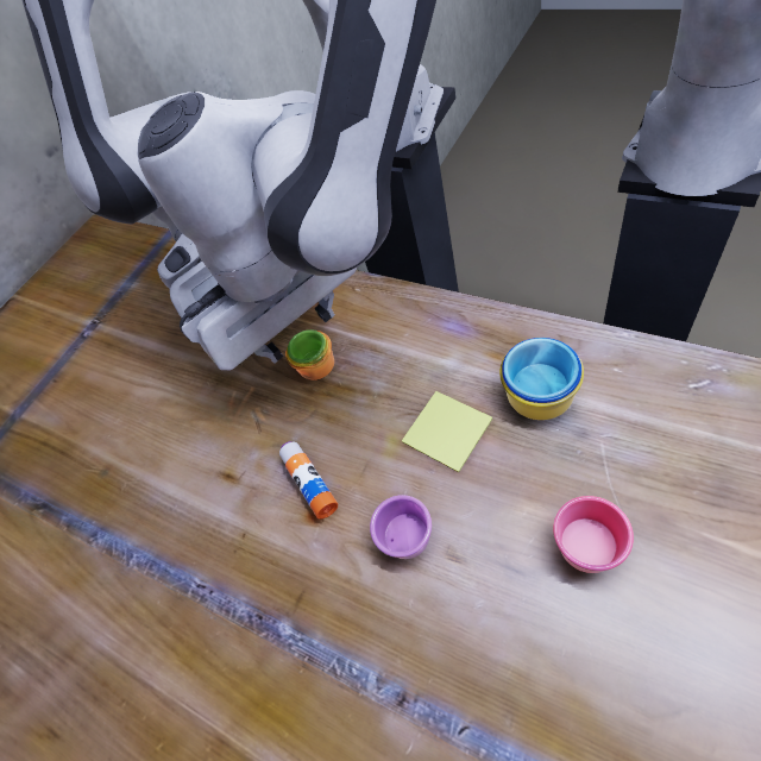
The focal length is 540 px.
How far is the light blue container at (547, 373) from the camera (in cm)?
56.2
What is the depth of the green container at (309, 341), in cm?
71.1
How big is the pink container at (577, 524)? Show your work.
True size: about 6.8 cm
Edge pixels: (581, 497), (605, 570)
Apparent size = sqrt((605 - 581)^2 + (570 - 497)^2) = 77 px
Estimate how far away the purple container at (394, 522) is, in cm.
54.0
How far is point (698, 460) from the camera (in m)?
0.550
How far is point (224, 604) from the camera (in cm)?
57.8
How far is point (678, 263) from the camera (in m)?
0.821
